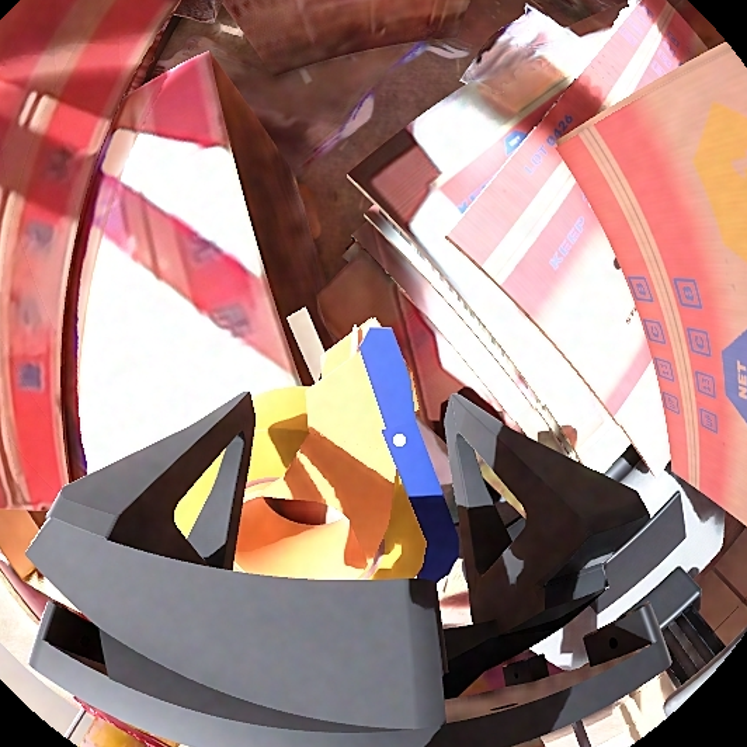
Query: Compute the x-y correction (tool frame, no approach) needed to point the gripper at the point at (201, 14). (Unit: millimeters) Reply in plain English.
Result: Needs 134 mm to the left and 248 mm up to point at the point at (201, 14).
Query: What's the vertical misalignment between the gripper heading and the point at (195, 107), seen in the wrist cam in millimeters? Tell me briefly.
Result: Estimate: 127 mm up.
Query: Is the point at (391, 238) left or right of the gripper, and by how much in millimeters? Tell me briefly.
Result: It's 35 mm to the right.
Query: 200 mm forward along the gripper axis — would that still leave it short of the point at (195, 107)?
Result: No.
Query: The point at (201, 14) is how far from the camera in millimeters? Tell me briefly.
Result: I'd say 166 mm.
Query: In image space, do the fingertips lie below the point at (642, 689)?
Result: No.
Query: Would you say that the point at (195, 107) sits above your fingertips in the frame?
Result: Yes.
